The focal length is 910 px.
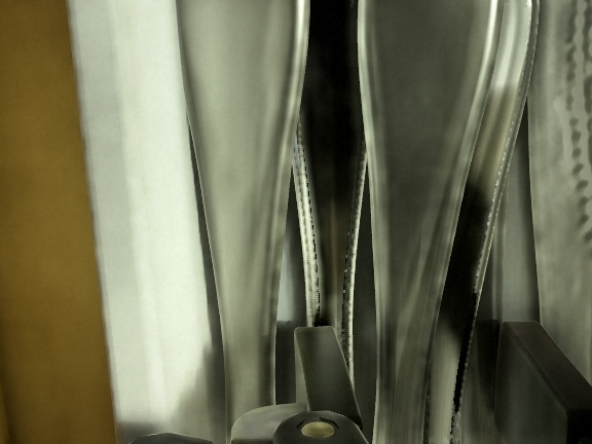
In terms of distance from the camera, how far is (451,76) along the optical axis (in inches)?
5.80

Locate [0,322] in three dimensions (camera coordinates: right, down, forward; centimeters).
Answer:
(-5.6, 1.9, 17.1)

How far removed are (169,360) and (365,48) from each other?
0.059 m

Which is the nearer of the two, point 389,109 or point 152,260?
point 152,260

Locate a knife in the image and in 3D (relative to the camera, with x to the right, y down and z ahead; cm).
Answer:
(242,147), at (-0.9, -1.3, 15.5)

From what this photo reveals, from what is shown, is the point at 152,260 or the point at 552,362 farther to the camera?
the point at 552,362

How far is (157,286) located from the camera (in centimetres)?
12.8

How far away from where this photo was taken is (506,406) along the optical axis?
164 mm

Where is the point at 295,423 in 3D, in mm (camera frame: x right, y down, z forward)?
(0, 27, 123)

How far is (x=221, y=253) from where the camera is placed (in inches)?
6.33

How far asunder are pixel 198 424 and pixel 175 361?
2.4 centimetres

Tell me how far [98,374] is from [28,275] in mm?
24

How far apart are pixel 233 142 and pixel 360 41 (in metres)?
0.027

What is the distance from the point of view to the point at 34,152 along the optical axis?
16.3 cm

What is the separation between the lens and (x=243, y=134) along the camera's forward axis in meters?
0.154

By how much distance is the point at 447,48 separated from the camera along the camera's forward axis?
146 mm

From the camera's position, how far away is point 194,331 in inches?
6.22
